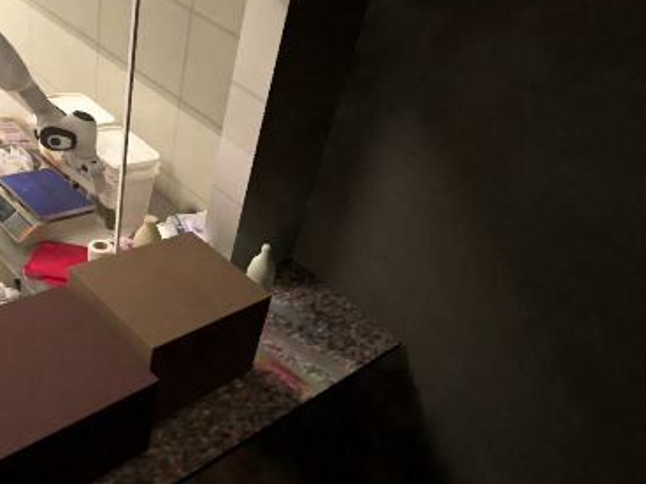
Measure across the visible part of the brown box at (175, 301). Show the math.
Physical size ≈ 42.5 cm
Endpoints: (140, 245), (227, 383)
Apparent size = √((227 − 140)² + (383 − 245)²) = 163 px
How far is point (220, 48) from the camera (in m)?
2.076
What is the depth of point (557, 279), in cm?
156.8
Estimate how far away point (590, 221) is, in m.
1.468
